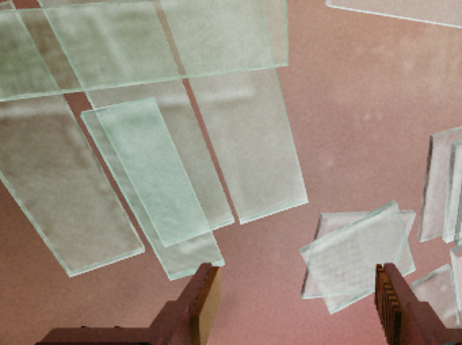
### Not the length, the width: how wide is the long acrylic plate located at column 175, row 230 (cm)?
2.4

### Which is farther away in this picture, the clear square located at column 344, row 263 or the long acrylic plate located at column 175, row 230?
clear square

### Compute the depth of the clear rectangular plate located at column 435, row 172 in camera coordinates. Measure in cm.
22.1

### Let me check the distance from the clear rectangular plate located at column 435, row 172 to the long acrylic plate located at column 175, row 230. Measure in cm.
11.9

